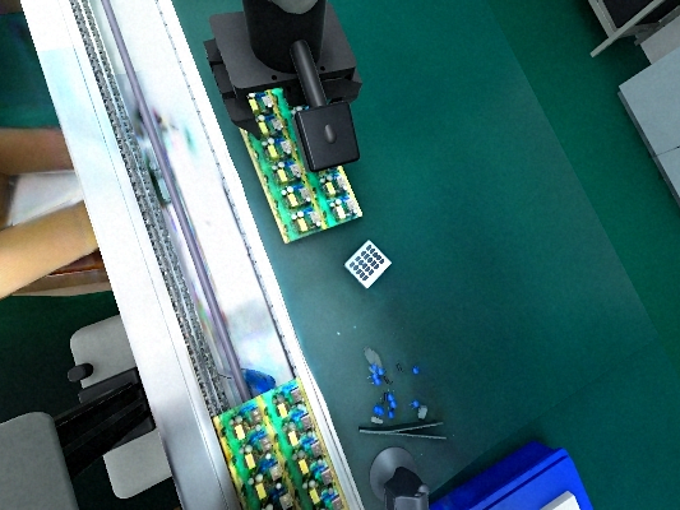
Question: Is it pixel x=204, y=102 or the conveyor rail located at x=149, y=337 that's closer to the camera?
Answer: conveyor rail located at x=149, y=337

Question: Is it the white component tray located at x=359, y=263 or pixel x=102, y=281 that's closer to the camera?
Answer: white component tray located at x=359, y=263

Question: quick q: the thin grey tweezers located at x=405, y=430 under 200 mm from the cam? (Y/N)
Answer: N

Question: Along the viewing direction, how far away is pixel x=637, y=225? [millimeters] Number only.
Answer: 1297

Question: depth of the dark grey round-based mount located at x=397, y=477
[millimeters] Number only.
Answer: 246

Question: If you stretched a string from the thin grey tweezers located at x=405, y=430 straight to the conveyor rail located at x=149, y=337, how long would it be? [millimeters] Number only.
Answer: 298

